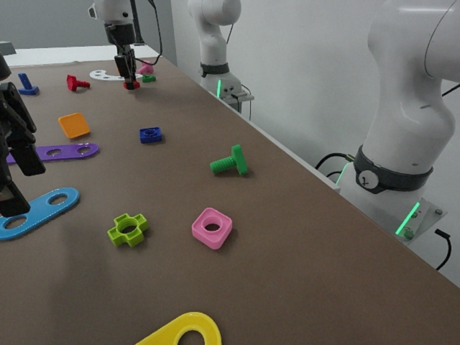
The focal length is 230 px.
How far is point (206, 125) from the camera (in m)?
0.549
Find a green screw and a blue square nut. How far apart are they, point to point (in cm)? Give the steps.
Green screw: pixel (226, 164), depth ≈ 38.5 cm
Blue square nut: pixel (155, 137), depth ≈ 46.9 cm
Gap across the image ≈ 15.7 cm
Depth gap = 46.9 - 38.5 = 8.4 cm
Total distance = √(gap across the image² + depth gap²) = √(15.7² + 8.4²) = 17.8 cm
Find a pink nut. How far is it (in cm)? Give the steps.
Location: (211, 238)
Edge pixels: (197, 217), (226, 237)
Apparent size = √((226 - 197)² + (237 - 217)²) = 35 px
True size ≈ 4.5 cm
Depth = focal length · true size / apparent size = 230 · 4.5 / 35 = 29.6 cm
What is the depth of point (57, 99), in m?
0.661
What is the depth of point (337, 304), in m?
0.229
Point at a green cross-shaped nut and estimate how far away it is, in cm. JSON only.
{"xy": [131, 238], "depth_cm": 26.7}
